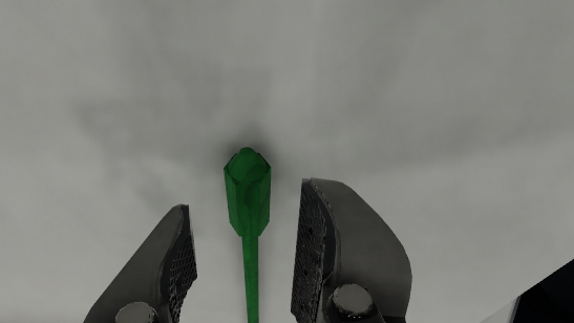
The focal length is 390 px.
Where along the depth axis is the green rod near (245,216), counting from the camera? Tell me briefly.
Somewhere near 15.7 centimetres.
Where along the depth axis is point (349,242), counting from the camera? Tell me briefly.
Close to 8.7 centimetres.
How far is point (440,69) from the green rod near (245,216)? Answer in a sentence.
My estimate is 8.8 centimetres.
